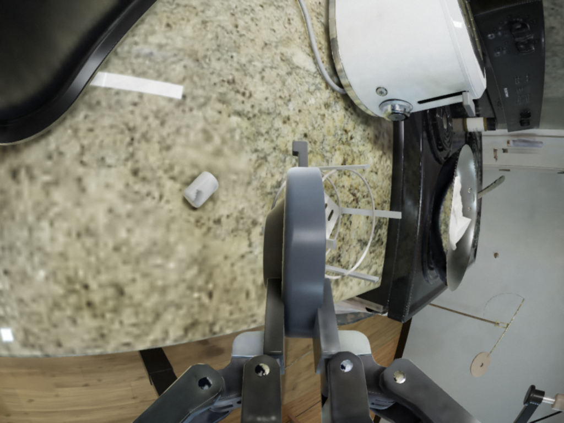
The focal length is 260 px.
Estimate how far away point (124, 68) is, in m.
0.175
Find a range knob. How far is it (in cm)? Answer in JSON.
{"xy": [517, 33], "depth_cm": 27.8}
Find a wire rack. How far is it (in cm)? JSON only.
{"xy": [336, 209], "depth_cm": 33.9}
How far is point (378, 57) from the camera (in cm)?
26.8
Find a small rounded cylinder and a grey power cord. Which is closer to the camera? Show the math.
Small rounded cylinder: pixel (195, 196), depth ≈ 21.7 cm
Grey power cord: pixel (327, 78), depth ≈ 32.0 cm
Depths: 21.7 < 32.0
Closer: small rounded cylinder
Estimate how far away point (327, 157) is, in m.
0.340
